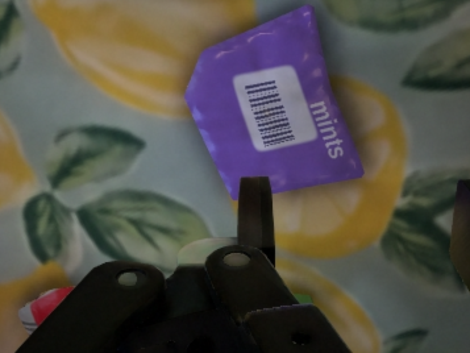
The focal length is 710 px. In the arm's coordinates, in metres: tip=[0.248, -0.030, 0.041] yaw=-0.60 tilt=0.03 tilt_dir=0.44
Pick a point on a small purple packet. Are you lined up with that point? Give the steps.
Small purple packet: pixel (279, 123)
Going straight down, the gripper lands at: (313, 108)
Gap right in the image ≈ -0.012 m
Gap up in the image ≈ -0.006 m
Image right, in the arm's axes = (cos(yaw), sin(yaw)) = (cos(-0.60), sin(-0.60)) = (0.825, -0.565)
Image up, in the arm's axes = (-sin(yaw), cos(yaw)) = (0.565, 0.825)
Move = gap right × image right + gap up × image up = -0.012 × (0.825, -0.565) + (-0.006) × (0.565, 0.825) = (-0.013, 0.002) m
Target = tip + move = (0.248, -0.030) + (-0.013, 0.002) = (0.235, -0.028) m
Length of the move = √((-0.013)² + 0.002²) = 0.013 m
Lined up (within 0.02 m)? 0.013 < 0.02, so yes
